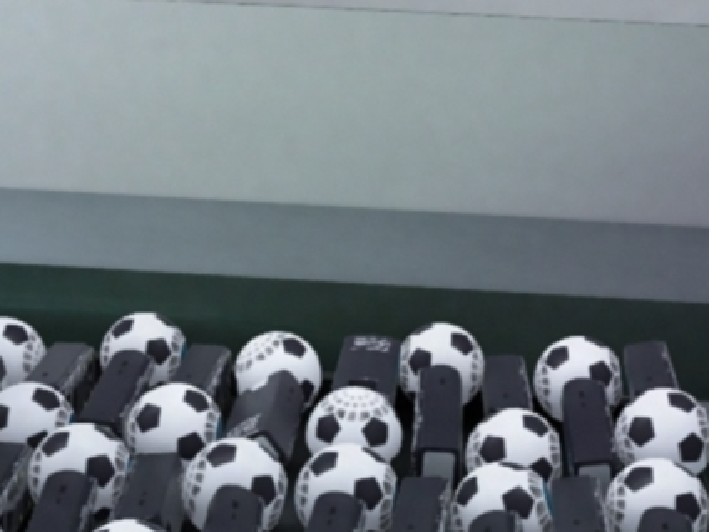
point <512, 526> camera range = 929 millimetres
point <69, 524>/point <343, 365> farther from lens = point <343, 365>
point <69, 524>–the soccer ball gadget located at <442, 375> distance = 327 millimetres
the soccer ball gadget located at <442, 375> distance to camera = 1142 millimetres
point <173, 470> distance from viewpoint = 990 millimetres
point <173, 419> distance from lens = 1058 millimetres
